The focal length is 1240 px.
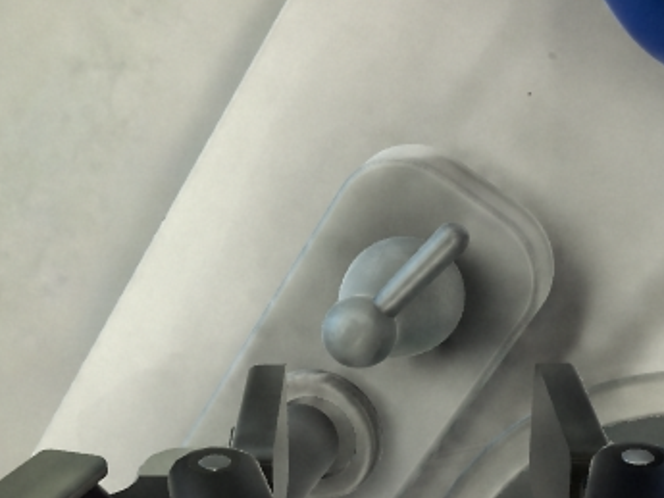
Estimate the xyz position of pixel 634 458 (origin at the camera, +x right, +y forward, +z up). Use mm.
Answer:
(39, 157, -27)

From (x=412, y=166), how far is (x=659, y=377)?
0.268 feet

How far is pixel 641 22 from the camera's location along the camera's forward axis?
0.663ft

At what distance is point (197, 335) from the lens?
351 mm

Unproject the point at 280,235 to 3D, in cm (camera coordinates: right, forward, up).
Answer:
(-1.4, 33.6, 0.4)

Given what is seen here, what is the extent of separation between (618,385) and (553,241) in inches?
1.59

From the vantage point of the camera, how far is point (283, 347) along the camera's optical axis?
322 mm

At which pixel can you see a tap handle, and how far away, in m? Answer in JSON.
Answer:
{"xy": [424, 279], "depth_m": 0.259}

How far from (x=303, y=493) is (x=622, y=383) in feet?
0.28

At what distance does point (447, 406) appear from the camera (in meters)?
0.31

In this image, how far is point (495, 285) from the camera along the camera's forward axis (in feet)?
0.99

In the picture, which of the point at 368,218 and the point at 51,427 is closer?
the point at 368,218

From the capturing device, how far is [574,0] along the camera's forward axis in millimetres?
299

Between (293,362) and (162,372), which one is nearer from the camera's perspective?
(293,362)

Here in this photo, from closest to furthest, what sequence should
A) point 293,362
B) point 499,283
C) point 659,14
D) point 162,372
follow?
point 659,14 → point 499,283 → point 293,362 → point 162,372

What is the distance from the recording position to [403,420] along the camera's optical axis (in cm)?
31.6

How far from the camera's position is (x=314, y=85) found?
32.5 centimetres
